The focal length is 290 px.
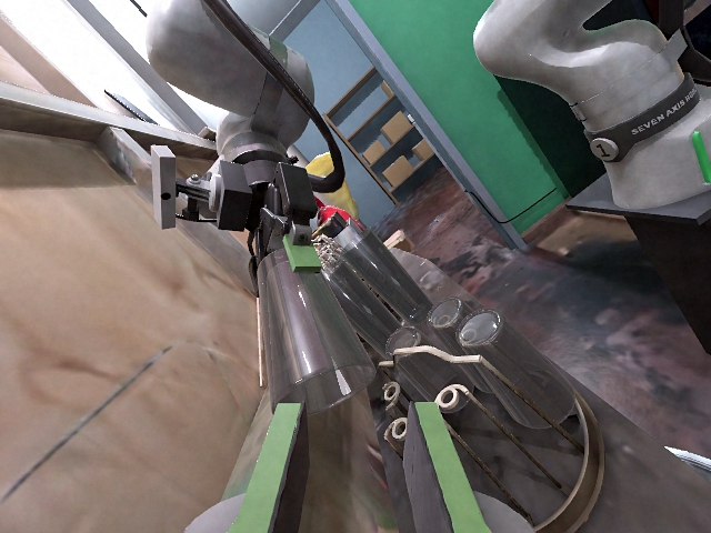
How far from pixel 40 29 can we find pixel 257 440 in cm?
115.7

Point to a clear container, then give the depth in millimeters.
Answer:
(417,307), 648 millimeters

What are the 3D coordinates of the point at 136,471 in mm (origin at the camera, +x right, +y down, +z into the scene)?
(-227, 212, 298)

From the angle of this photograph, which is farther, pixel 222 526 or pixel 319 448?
pixel 319 448

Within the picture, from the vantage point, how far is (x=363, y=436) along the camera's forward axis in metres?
0.670

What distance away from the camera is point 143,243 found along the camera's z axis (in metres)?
0.525

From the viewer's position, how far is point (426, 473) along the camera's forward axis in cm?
7.0

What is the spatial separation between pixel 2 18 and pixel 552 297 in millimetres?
1653

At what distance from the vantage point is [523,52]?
0.418m

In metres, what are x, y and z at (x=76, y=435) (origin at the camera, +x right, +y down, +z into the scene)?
(-0.271, 0.165, 0.280)

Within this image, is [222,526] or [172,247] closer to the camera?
[222,526]

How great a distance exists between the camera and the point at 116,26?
110.1 centimetres

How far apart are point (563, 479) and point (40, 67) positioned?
109.5 centimetres

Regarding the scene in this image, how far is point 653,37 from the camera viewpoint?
0.361 meters

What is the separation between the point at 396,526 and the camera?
553 mm

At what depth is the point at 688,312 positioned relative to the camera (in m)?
0.609

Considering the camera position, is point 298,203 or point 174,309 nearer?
point 298,203

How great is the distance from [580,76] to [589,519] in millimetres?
517
